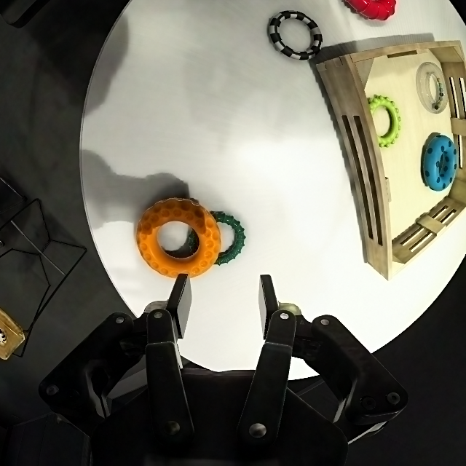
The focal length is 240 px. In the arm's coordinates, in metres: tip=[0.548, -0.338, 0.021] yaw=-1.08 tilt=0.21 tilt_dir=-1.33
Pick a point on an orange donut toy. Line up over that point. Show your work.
Orange donut toy: pixel (172, 212)
Spot straight below the gripper: (208, 230)
Gap right in the image: about -0.033 m
Gap up in the image: about 0.020 m
Image right, in the arm's axes = (cos(yaw), sin(yaw)) = (cos(-1.08), sin(-1.08)) = (0.471, -0.882)
Image up, in the arm's axes = (-sin(yaw), cos(yaw)) = (0.882, 0.471)
Move = gap right * image right + gap up * image up = -0.033 * (0.471, -0.882) + 0.020 * (0.882, 0.471) = (0.002, 0.039) m
Target = tip + move = (0.548, -0.338) + (0.002, 0.039) = (0.550, -0.299) m
Distance to move = sqrt(0.002^2 + 0.039^2) = 0.039 m
Lined up before the move (within 0.02 m)? 0.039 >= 0.02, so no
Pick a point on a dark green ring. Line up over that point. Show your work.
Dark green ring: pixel (235, 226)
Spot straight below the gripper: (208, 230)
Gap right in the image: about 0.031 m
Gap up in the image: about -0.008 m
Image right, in the arm's axes = (cos(yaw), sin(yaw)) = (cos(-1.08), sin(-1.08)) = (0.471, -0.882)
Image up, in the arm's axes = (-sin(yaw), cos(yaw)) = (0.882, 0.471)
Move = gap right * image right + gap up * image up = 0.031 * (0.471, -0.882) + (-0.008) * (0.882, 0.471) = (0.008, -0.031) m
Target = tip + move = (0.548, -0.338) + (0.008, -0.031) = (0.556, -0.369) m
Distance to move = sqrt(0.008^2 + (-0.031)^2) = 0.032 m
Lined up before the move (within 0.02 m)? 0.032 >= 0.02, so no
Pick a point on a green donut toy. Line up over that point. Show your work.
Green donut toy: pixel (391, 108)
Spot straight below the gripper: (208, 230)
Gap right in the image: about 0.232 m
Gap up in the image: about 0.140 m
Image right, in the arm's axes = (cos(yaw), sin(yaw)) = (cos(-1.08), sin(-1.08)) = (0.471, -0.882)
Image up, in the arm's axes = (-sin(yaw), cos(yaw)) = (0.882, 0.471)
Move = gap right * image right + gap up * image up = 0.232 * (0.471, -0.882) + 0.140 * (0.882, 0.471) = (0.233, -0.139) m
Target = tip + move = (0.548, -0.338) + (0.233, -0.139) = (0.781, -0.477) m
Distance to move = sqrt(0.233^2 + (-0.139)^2) = 0.271 m
Lined up before the move (within 0.02 m)? 0.271 >= 0.02, so no
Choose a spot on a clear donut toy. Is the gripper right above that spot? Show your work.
Clear donut toy: pixel (422, 90)
Spot straight below the gripper: (208, 230)
Gap right in the image: about 0.297 m
Gap up in the image: about 0.183 m
Image right, in the arm's axes = (cos(yaw), sin(yaw)) = (cos(-1.08), sin(-1.08)) = (0.471, -0.882)
Image up, in the arm's axes = (-sin(yaw), cos(yaw)) = (0.882, 0.471)
Move = gap right * image right + gap up * image up = 0.297 * (0.471, -0.882) + 0.183 * (0.882, 0.471) = (0.301, -0.176) m
Target = tip + move = (0.548, -0.338) + (0.301, -0.176) = (0.849, -0.514) m
Distance to move = sqrt(0.301^2 + (-0.176)^2) = 0.349 m
Lined up (within 0.02 m)? 0.349 >= 0.02, so no
